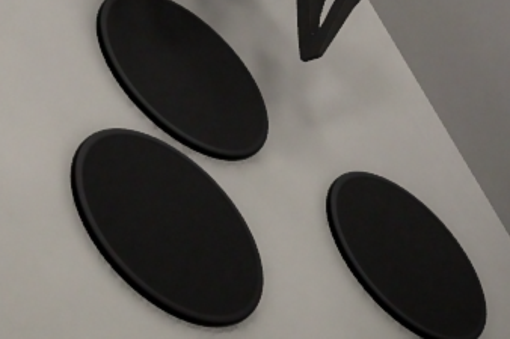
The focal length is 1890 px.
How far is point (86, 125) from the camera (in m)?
0.90
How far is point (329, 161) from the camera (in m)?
1.03
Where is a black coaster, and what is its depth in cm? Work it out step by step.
Position in the image: (215, 255)
Edge pixels: (81, 143), (251, 313)
Size in pixels = sqrt((251 - 81)^2 + (313 - 143)^2) = 240 px
Physical size: about 11.2 cm
Distance = focal length * physical size / size in pixels = 1890 * 11.2 / 240 = 88.2 cm
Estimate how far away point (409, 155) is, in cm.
110.0
